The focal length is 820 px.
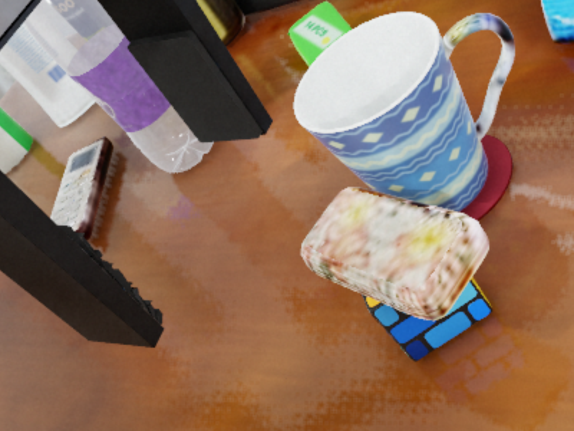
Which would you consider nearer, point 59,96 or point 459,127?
point 459,127

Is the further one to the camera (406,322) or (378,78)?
(378,78)

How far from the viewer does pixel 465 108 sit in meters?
0.479

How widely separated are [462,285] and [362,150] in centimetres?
10.4

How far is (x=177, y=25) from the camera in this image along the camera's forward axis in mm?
256

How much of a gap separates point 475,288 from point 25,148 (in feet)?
2.231

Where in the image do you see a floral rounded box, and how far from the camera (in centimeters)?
[346, 237], 44.1 centimeters

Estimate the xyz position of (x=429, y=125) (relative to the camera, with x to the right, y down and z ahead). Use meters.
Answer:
(0.079, -0.050, 0.453)

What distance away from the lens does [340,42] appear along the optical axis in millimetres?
509

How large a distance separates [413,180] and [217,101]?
22.5 centimetres

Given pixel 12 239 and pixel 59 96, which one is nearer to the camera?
pixel 12 239

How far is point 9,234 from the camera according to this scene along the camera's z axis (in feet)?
0.683

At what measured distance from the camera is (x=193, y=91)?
27.5cm

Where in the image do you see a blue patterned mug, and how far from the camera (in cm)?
(396, 134), 44.8 cm

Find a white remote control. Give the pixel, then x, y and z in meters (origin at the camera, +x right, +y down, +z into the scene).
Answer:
(79,211), at (-0.189, -0.003, 0.764)

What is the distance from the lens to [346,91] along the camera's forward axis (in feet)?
1.711

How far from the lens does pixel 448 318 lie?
0.440 m

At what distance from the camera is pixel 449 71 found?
0.459 m

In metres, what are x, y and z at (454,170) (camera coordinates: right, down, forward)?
(0.099, -0.027, 0.481)

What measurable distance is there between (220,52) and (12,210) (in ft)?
0.302
